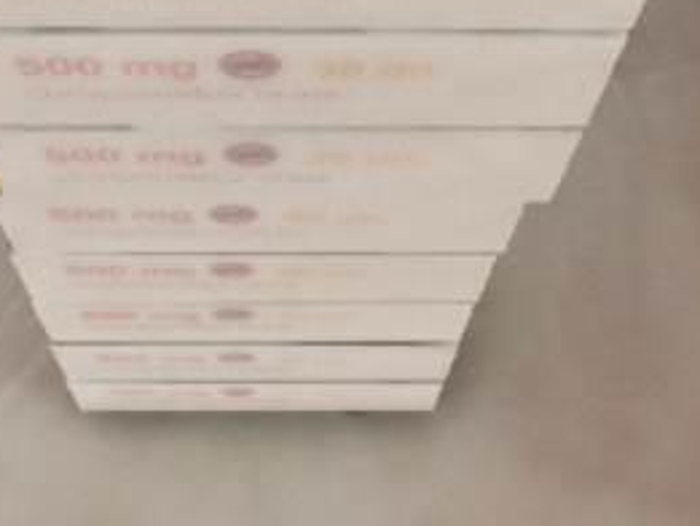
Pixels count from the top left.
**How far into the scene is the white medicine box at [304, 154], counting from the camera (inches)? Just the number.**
6.9

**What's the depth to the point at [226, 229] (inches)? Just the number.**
8.0

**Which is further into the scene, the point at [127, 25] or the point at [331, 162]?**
point at [331, 162]

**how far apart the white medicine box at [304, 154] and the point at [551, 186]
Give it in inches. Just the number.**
1.3

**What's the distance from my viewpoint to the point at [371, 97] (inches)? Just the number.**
6.4

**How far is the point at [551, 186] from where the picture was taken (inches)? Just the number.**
7.4

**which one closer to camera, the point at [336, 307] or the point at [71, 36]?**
point at [71, 36]

